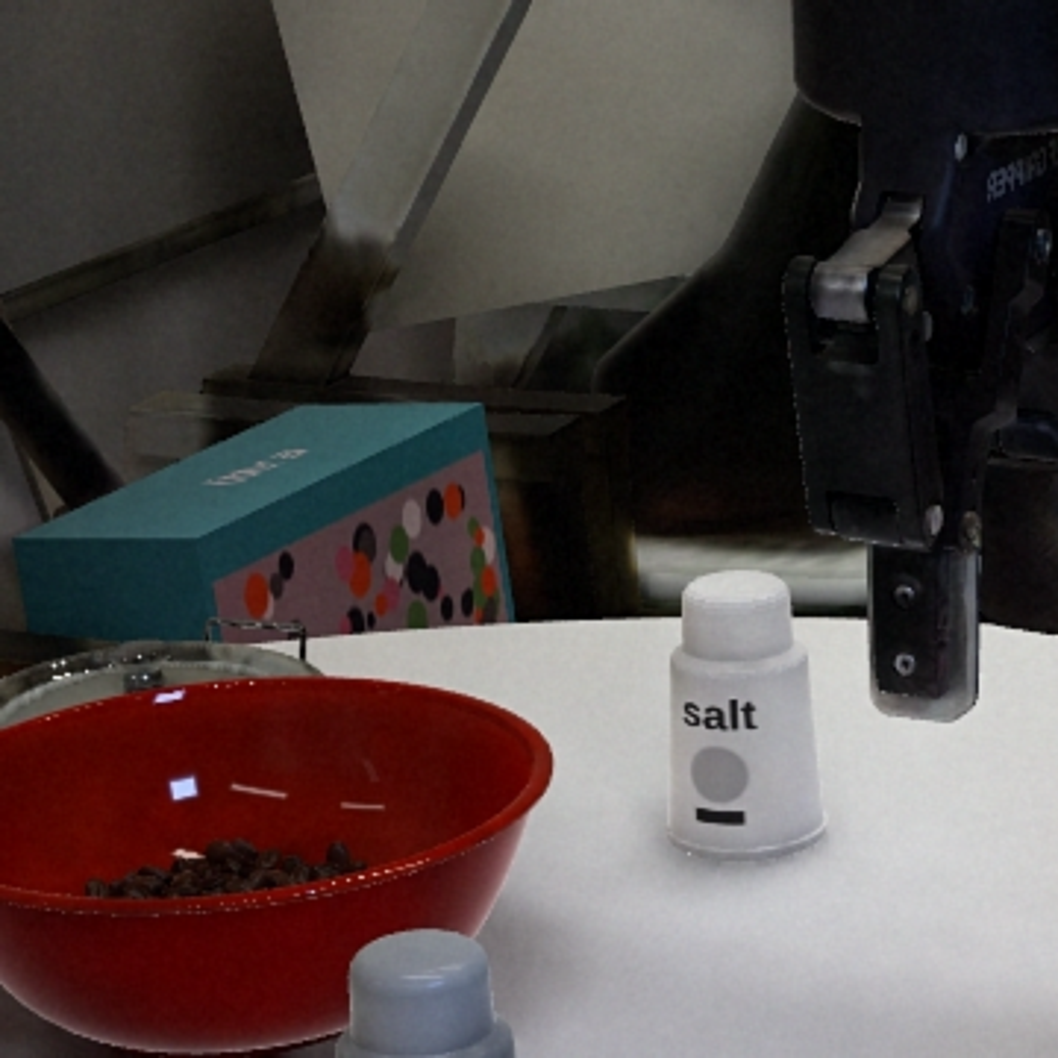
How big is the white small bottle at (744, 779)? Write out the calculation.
True size ≈ 5.5 cm
Endpoints: (739, 661), (749, 860)
Size in the image = √((749 - 739)² + (860 - 661)²) = 199 px
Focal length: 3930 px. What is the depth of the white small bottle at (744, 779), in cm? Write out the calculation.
Distance = focal length × true size / size in the image = 3930 × 5.5 / 199 = 108.6 cm
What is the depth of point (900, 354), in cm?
74.8
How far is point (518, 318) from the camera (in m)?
2.659
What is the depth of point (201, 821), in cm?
104.5
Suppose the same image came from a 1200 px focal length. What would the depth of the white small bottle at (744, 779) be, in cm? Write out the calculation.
Distance = focal length × true size / size in the image = 1200 × 5.5 / 199 = 33.2 cm
